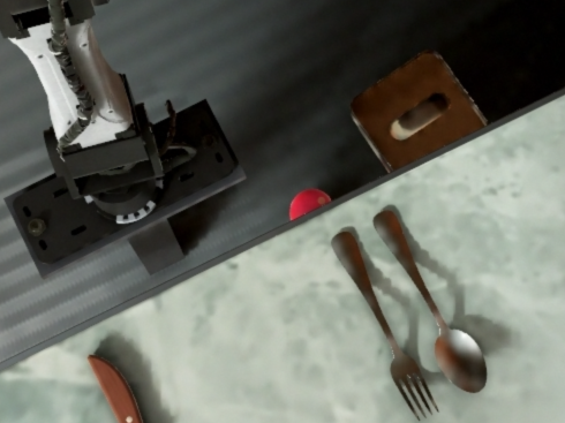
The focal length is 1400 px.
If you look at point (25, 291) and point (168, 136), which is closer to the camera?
point (168, 136)

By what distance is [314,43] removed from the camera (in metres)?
1.667

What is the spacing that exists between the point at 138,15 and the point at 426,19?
34.3 cm

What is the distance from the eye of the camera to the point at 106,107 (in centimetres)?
110.7

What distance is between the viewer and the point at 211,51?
65.63 inches

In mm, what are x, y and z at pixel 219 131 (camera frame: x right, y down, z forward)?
(-59, -74, 1312)

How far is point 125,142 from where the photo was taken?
1.153 meters

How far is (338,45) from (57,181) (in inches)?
19.35

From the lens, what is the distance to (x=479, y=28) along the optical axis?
65.59 inches

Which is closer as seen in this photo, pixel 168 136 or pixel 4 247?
pixel 168 136

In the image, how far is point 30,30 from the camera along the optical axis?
978mm

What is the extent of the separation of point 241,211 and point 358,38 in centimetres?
25.1

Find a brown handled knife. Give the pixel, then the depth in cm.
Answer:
[125, 417], 124.9 cm

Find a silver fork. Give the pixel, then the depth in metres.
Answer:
(355, 266), 1.283 metres

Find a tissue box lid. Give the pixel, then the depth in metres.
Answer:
(427, 68), 1.563 metres

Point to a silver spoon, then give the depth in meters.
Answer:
(465,359), 1.264 meters

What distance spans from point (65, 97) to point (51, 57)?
63 mm

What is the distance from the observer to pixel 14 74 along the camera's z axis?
1.666m

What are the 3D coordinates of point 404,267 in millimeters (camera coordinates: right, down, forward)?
(111, 52, 1280)

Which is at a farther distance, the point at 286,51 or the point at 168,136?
the point at 286,51

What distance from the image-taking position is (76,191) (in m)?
1.213
